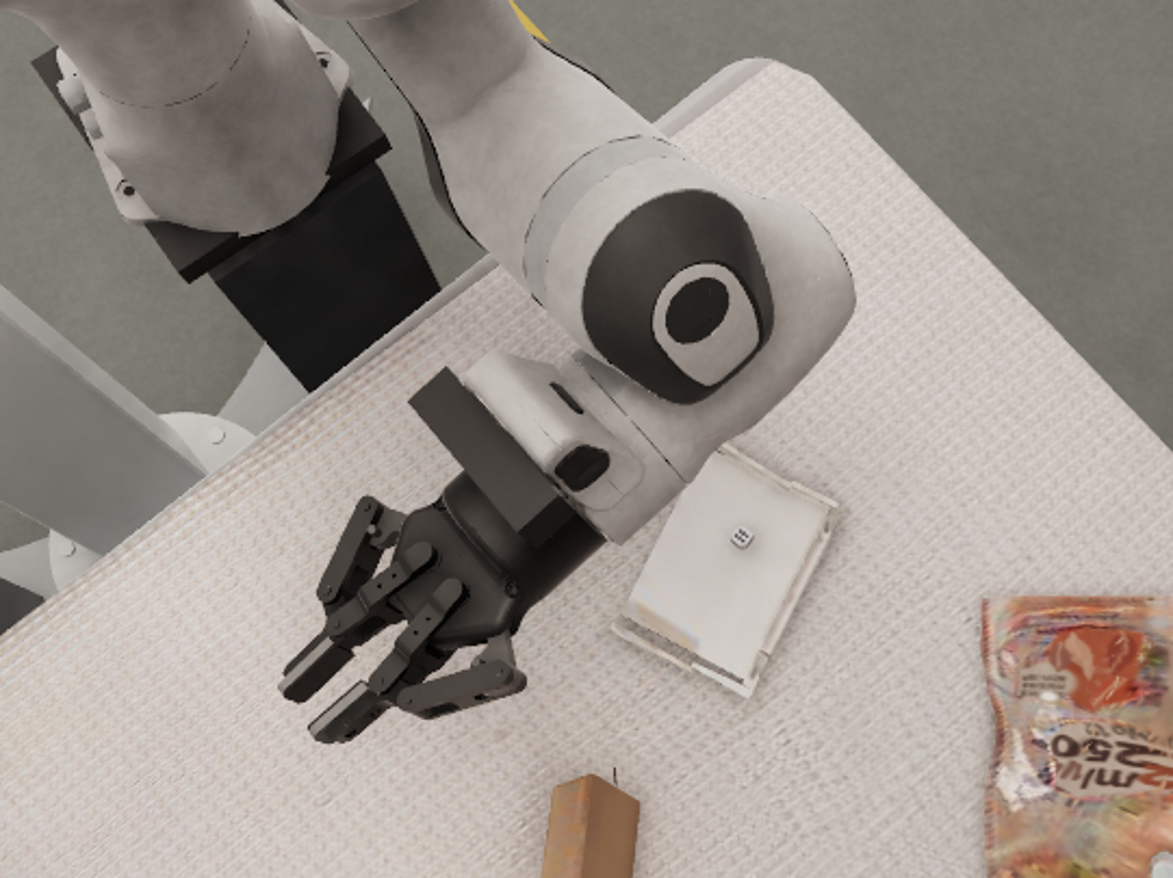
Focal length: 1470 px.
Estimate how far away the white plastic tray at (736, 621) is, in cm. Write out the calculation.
Physical span ≈ 14.0 cm
Edges: (677, 667), (779, 477)
Span in the image = sqrt((779 - 677)^2 + (667 - 477)^2) = 216 px
Depth = focal length * physical span / span in the image = 1470 * 14.0 / 216 = 95.3 cm
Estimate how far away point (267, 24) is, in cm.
93.3
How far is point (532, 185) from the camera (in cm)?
64.3
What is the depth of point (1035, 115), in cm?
176.7
